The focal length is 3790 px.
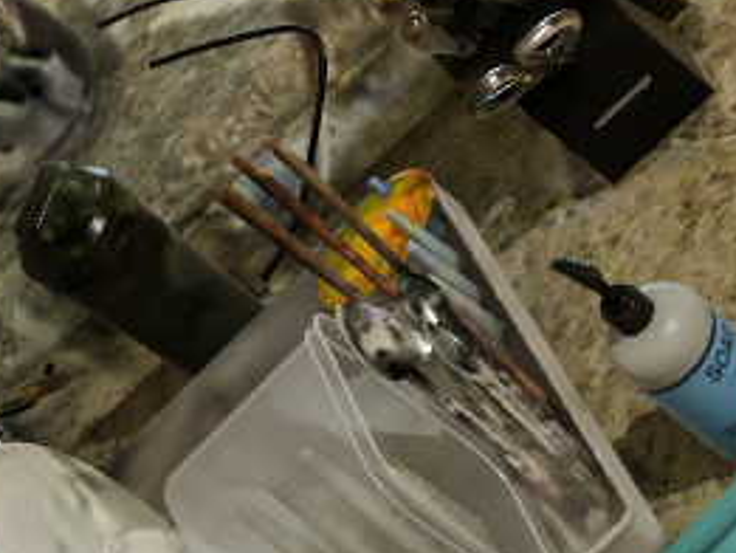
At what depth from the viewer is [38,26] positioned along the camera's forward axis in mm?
2804

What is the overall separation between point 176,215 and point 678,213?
1.309ft

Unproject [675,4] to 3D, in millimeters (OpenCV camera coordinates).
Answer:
(209, -185, 2565)

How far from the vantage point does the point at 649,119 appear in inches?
98.96

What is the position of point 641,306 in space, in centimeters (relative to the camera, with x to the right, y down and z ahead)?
(16.2, 1.8, 223.9)

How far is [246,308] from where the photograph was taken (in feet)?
8.732

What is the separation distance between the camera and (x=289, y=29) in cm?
263.0

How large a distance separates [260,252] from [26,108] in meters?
0.200

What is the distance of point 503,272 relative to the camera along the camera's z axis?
2.572 metres

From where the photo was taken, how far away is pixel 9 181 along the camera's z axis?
2784 millimetres

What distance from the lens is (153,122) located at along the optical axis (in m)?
2.733

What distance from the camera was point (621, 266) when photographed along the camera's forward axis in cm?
249.2
